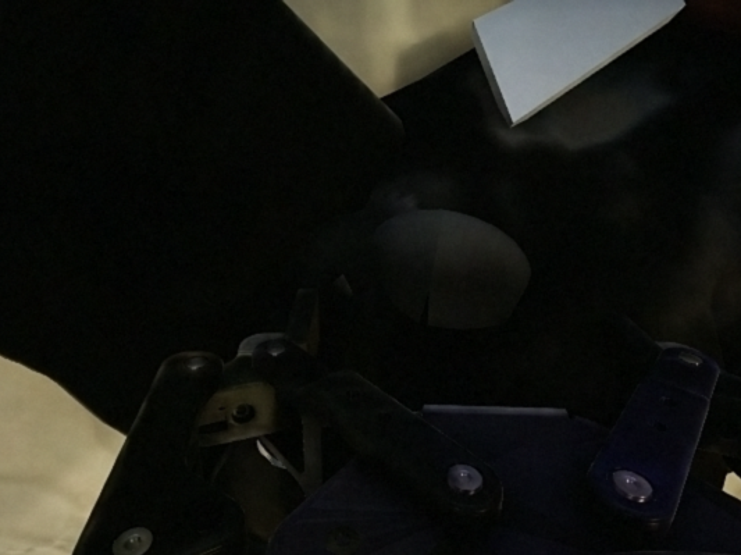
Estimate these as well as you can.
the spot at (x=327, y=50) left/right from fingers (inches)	left 1.6
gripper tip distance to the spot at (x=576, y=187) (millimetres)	73
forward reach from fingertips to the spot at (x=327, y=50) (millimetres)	25
